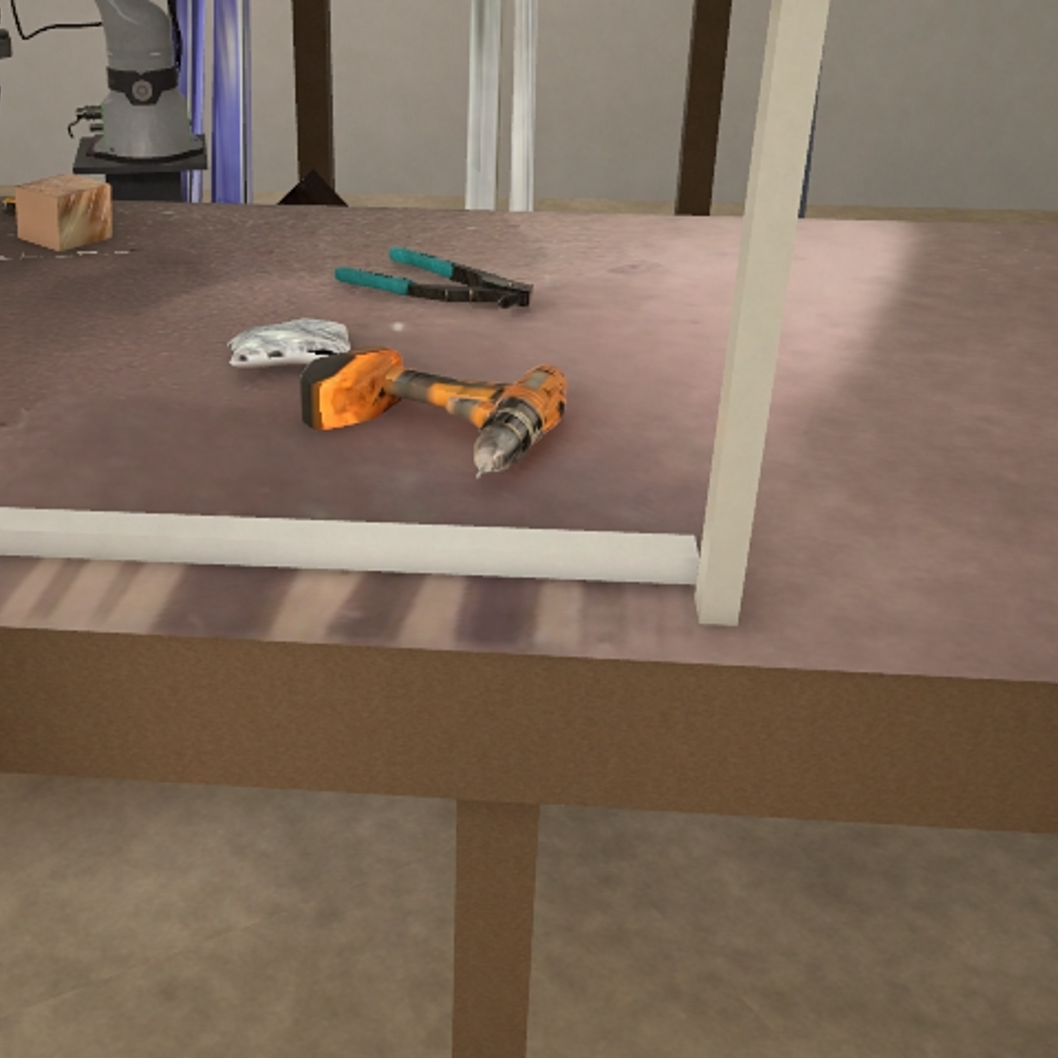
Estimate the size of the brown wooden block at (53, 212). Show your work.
Real size: about 13.0 cm
Edges: (18, 216), (109, 208)
Apparent size = sqrt((109 - 18)^2 + (216 - 208)^2) = 91 px
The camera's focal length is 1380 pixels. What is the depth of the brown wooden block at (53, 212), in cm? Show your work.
Distance = focal length * real size / apparent size = 1380 * 13.0 / 91 = 197.1 cm
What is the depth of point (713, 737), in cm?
106.1
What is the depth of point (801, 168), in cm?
89.6
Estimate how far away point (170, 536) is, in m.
1.136
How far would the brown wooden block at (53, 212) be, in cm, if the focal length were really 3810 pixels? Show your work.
Distance = focal length * real size / apparent size = 3810 * 13.0 / 91 = 544.3 cm
